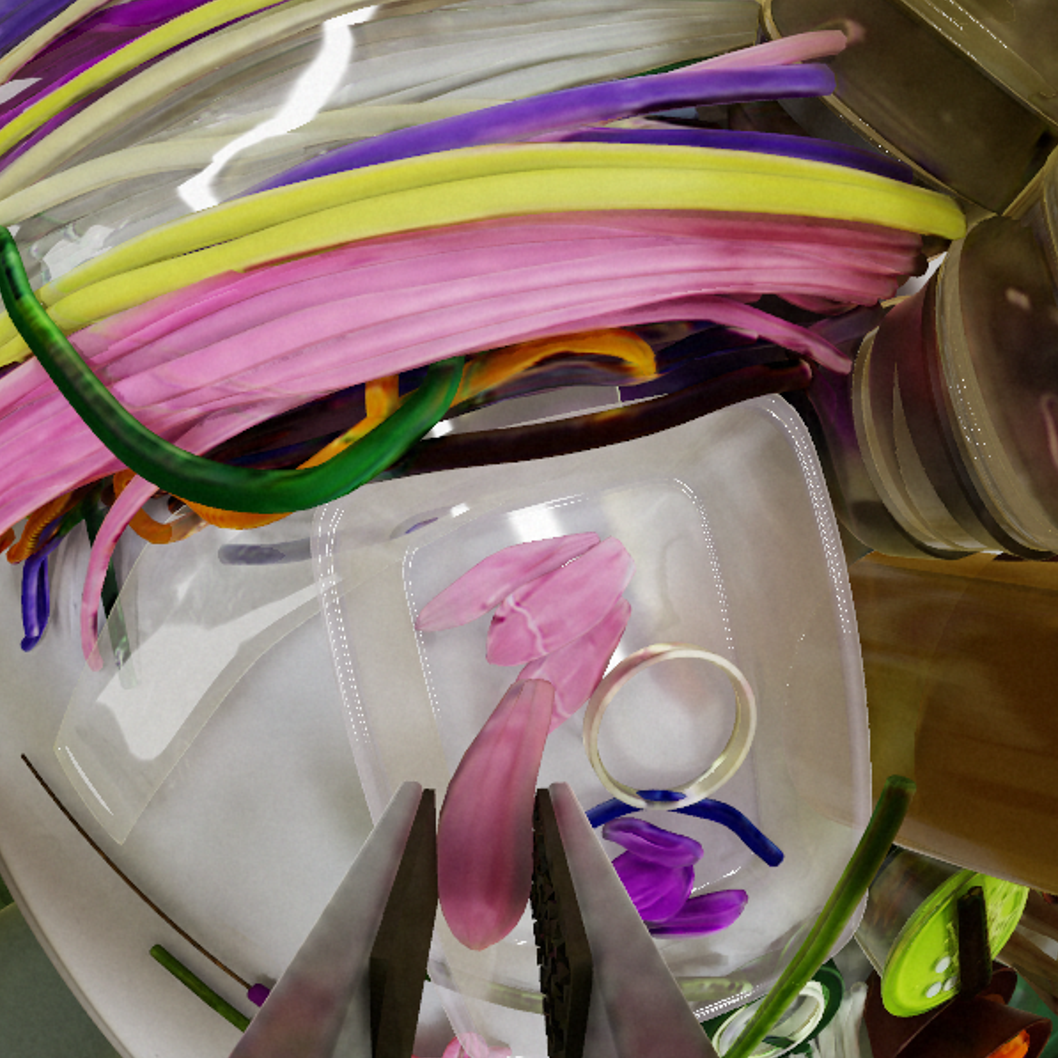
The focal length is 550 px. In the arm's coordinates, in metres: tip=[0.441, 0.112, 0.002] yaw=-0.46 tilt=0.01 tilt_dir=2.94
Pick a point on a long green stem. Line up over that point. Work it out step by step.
Long green stem: at (796, 980)
Going straight down, the gripper lands at: (489, 736)
Error right in the image ~ 0.081 m
Error up in the image ~ -0.062 m
Image right, in the arm's axes = (cos(yaw), sin(yaw)) = (cos(-0.46), sin(-0.46)) = (0.896, -0.444)
Image up, in the arm's axes = (-sin(yaw), cos(yaw)) = (0.444, 0.896)
Move = error right * image right + error up * image up = 0.081 * (0.896, -0.444) + (-0.062) * (0.444, 0.896) = (0.045, -0.092) m
New position = tip + move = (0.441, 0.112) + (0.045, -0.092) = (0.486, 0.020) m
Distance to move = sqrt(0.045**2 + (-0.092)**2) = 0.102 m
Lined up before the move (within 0.02 m)? 0.102 >= 0.02, so no
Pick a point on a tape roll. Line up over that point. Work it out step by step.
Tape roll: at (746, 727)
Going straight down, the gripper lands at: (489, 736)
Error right in the image ~ 0.079 m
Error up in the image ~ 0.001 m
Image right, in the arm's axes = (cos(yaw), sin(yaw)) = (cos(-0.46), sin(-0.46)) = (0.896, -0.444)
Image up, in the arm's axes = (-sin(yaw), cos(yaw)) = (0.444, 0.896)
Move = error right * image right + error up * image up = 0.079 * (0.896, -0.444) + 0.001 * (0.444, 0.896) = (0.071, -0.034) m
New position = tip + move = (0.441, 0.112) + (0.071, -0.034) = (0.512, 0.078) m
Distance to move = sqrt(0.071**2 + (-0.034)**2) = 0.079 m
Lined up before the move (within 0.02 m)? 0.079 >= 0.02, so no
